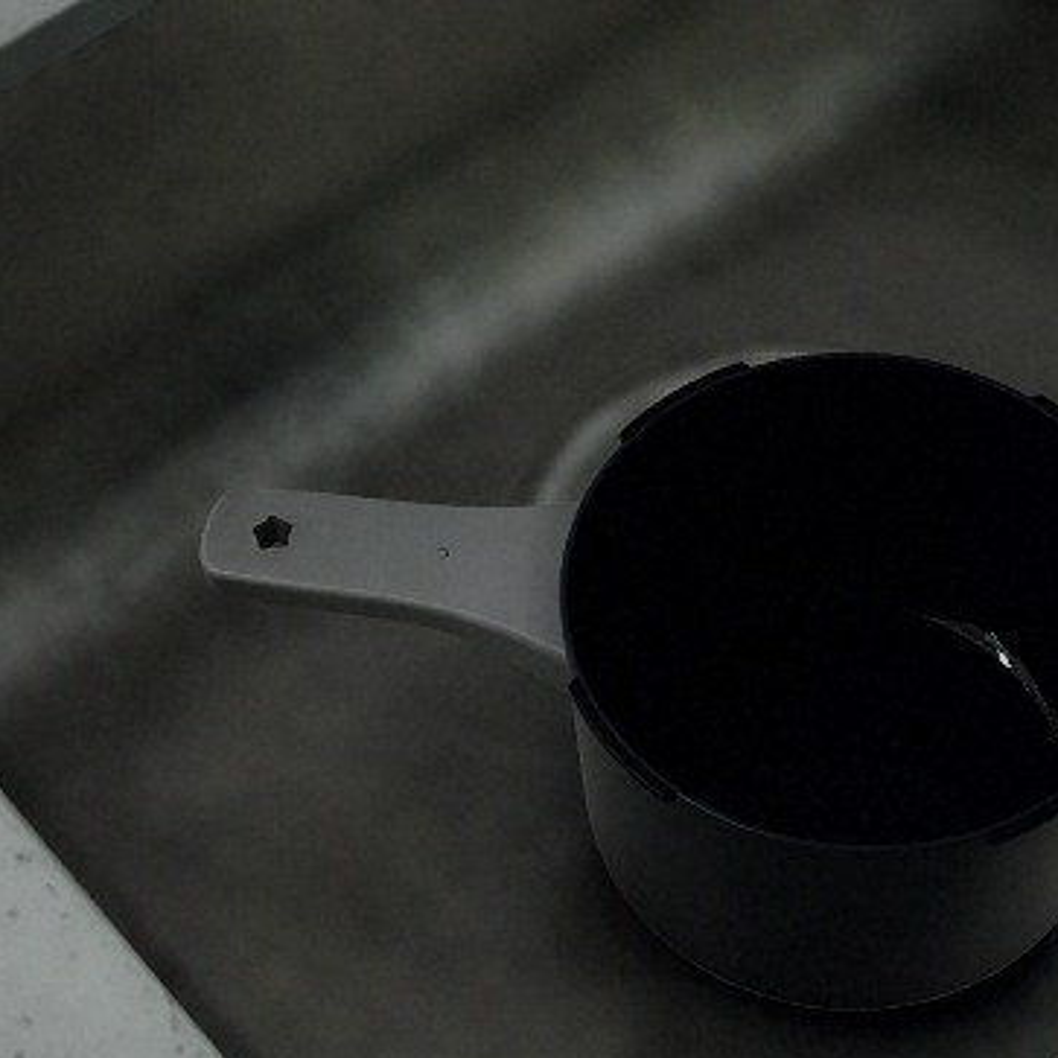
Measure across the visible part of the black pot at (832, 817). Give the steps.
Real size ≈ 11.1 cm
Edge pixels: (586, 801), (931, 361)
Size in pixels = sqrt((931 - 586)^2 + (801 - 361)^2) = 559 px
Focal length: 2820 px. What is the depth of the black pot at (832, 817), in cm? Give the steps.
Distance = focal length * real size / size in pixels = 2820 * 11.1 / 559 = 56.0 cm
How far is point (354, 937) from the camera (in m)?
0.577
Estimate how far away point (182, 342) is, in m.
0.620
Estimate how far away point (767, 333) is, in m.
0.661
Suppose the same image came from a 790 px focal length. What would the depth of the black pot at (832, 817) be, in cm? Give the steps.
Distance = focal length * real size / size in pixels = 790 * 11.1 / 559 = 15.7 cm
